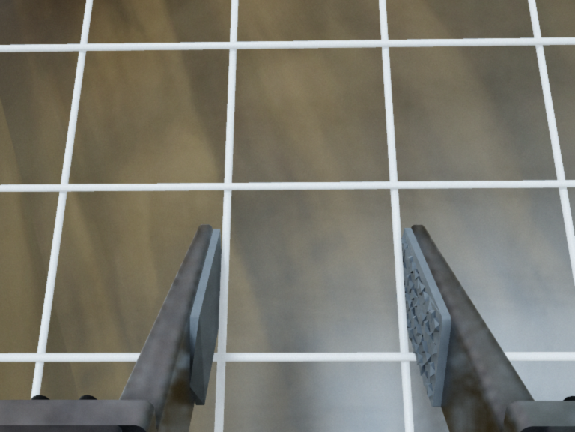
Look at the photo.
Q: Any idea how far the spot at <200, 346> is from the spot at <305, 357>, in inches?
A: Approx. 1.5 inches.
Q: Compute the norm of the vector from the white wire grid panel at <400, 287> to the spot at <70, 146>. Answer in inches.
A: Approx. 4.3 inches.
Q: I need the actual distance from the spot at <465, 403> to the spot at <430, 265>, not the on-screen one. Answer in inches.
A: Approx. 1.6 inches.
Q: Depth of the spot at <384, 42> from the viewer, in inches?
A: Approx. 8.0 inches.
Q: So how far is the spot at <384, 42> from the spot at <159, 421>, in inches?
A: Approx. 5.6 inches.
Q: Camera distance of the white wire grid panel at <400, 287>, in inches?
A: Approx. 6.9 inches.
Q: I want the one farther from the camera, the spot at <305, 357> or the spot at <159, 421>.
A: The spot at <305, 357>.
Q: The spot at <465, 403> nearer to the lens than the spot at <70, 146>?
A: Yes.
